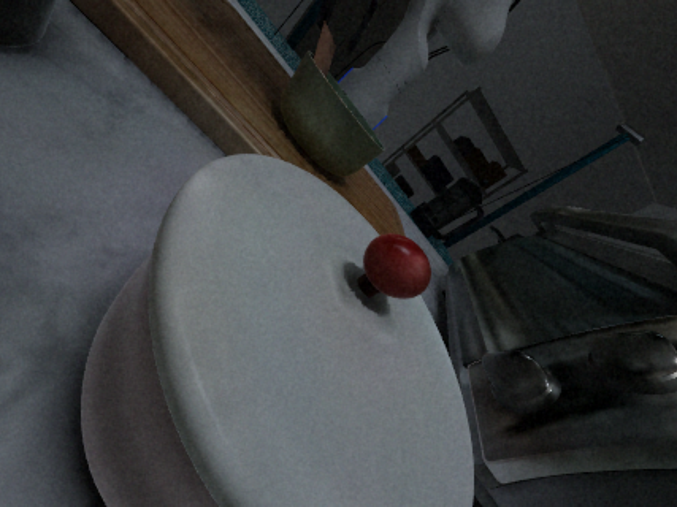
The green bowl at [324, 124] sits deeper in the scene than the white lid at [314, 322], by 154 mm.
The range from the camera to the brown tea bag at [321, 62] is 216 mm.
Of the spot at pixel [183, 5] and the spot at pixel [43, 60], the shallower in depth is the spot at pixel [43, 60].
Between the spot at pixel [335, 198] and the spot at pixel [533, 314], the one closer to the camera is the spot at pixel [335, 198].
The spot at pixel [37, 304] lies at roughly 67 mm from the camera.
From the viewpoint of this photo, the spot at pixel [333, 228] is 86 mm away.
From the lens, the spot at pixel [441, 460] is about 58 mm away.
